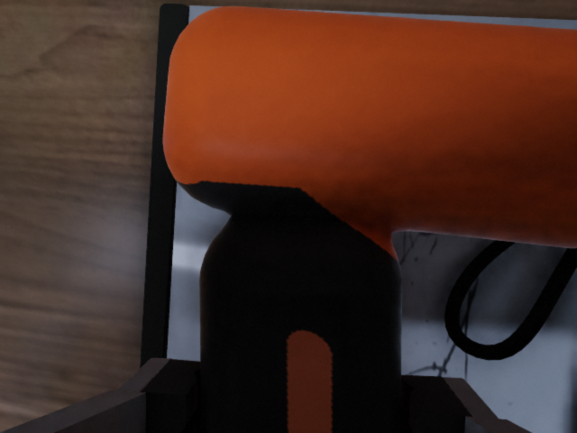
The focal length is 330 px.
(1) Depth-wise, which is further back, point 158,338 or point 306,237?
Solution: Point 158,338.
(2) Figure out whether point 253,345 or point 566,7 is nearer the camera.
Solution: Point 253,345.
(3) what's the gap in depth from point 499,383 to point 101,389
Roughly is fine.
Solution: 2 cm.
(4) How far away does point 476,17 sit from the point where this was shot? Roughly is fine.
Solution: 12 cm.
